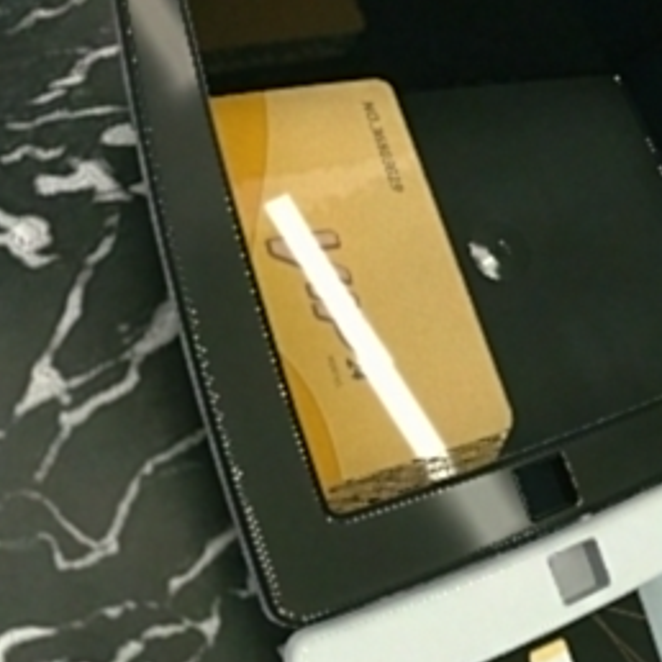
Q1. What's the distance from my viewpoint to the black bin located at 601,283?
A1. Roughly 190 millimeters.

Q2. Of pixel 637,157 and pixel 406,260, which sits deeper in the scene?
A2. Pixel 637,157.

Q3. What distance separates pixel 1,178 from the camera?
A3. Roughly 167 millimeters.

